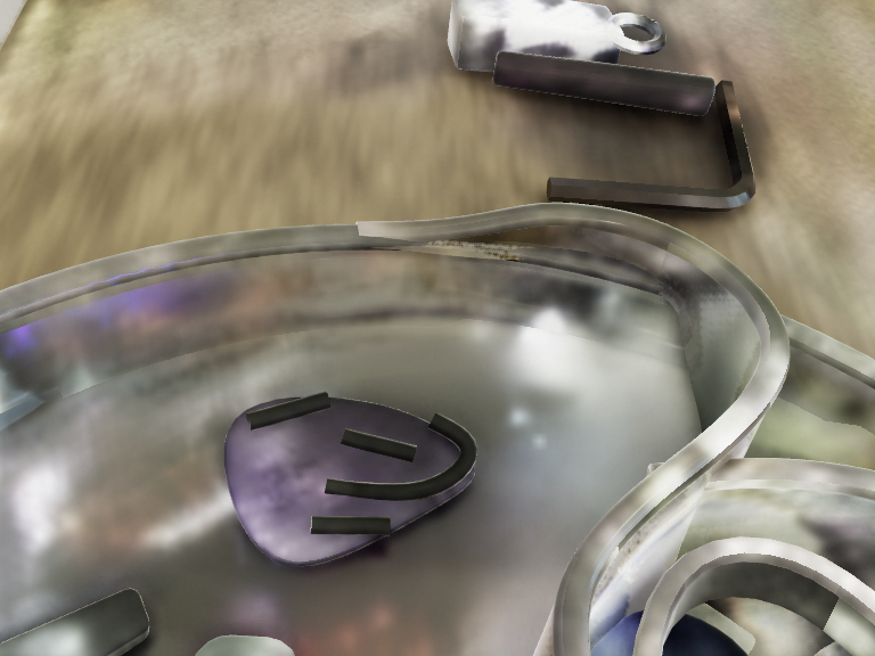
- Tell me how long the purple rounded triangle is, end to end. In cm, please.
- 5cm.
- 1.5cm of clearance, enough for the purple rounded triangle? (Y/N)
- N.
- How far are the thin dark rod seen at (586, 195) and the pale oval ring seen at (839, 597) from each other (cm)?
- 15cm.
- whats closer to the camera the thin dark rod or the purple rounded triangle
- The purple rounded triangle.
